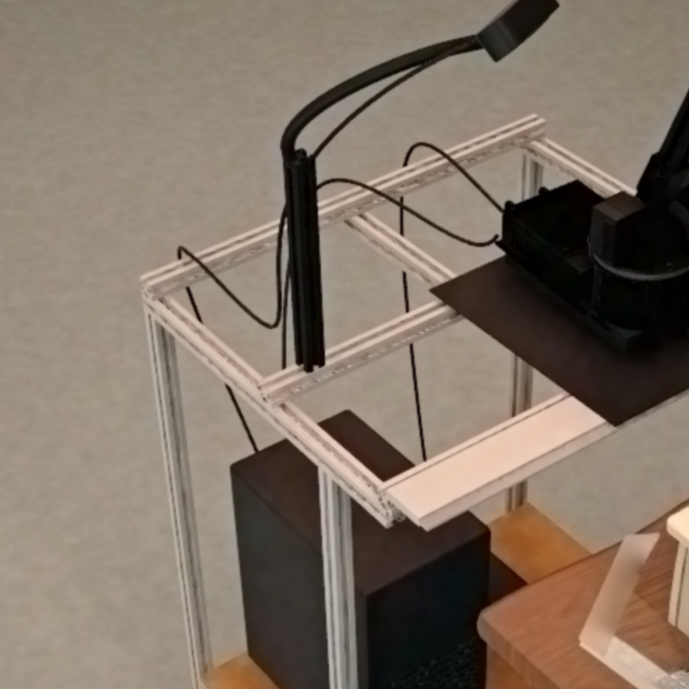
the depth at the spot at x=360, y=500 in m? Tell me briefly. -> Estimated at 1.44 m.
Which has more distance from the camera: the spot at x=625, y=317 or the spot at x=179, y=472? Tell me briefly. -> The spot at x=179, y=472 lies farther out.
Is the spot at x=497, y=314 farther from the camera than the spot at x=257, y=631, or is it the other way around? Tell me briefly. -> The spot at x=257, y=631.
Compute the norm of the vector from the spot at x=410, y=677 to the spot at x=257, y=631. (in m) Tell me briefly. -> approx 0.24 m
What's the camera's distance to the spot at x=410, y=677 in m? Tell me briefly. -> Maybe 1.76 m.
